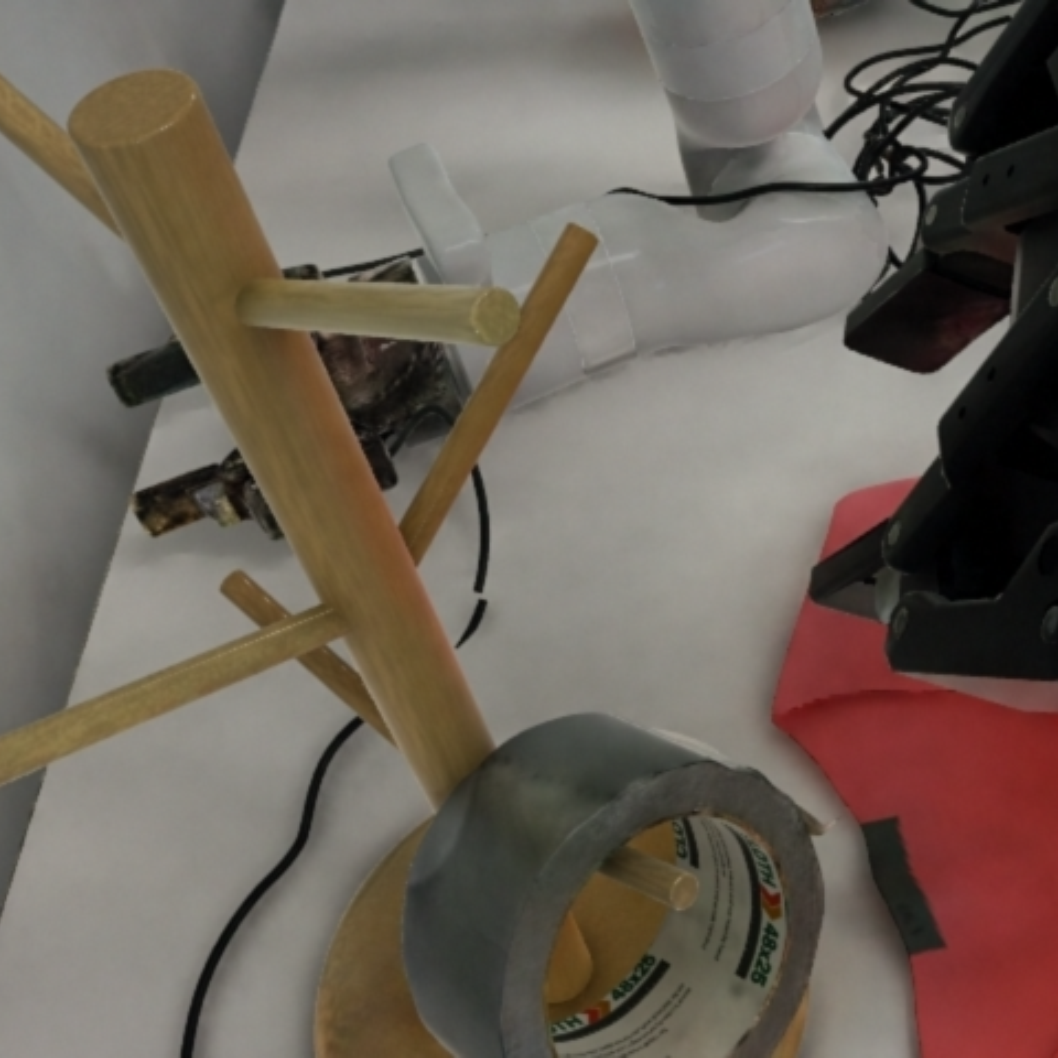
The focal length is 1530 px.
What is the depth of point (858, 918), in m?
0.519
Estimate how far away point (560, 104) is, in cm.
86.9
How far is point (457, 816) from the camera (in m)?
0.390
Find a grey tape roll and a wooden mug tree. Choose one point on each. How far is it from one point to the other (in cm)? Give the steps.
Grey tape roll: pixel (541, 825), depth ≈ 36.9 cm
Wooden mug tree: pixel (261, 325), depth ≈ 27.8 cm
Gap across the image ≈ 11.6 cm
Depth gap = 36.9 − 27.8 = 9.1 cm
Distance = √(gap across the image² + depth gap²) = √(11.6² + 9.1²) = 14.7 cm
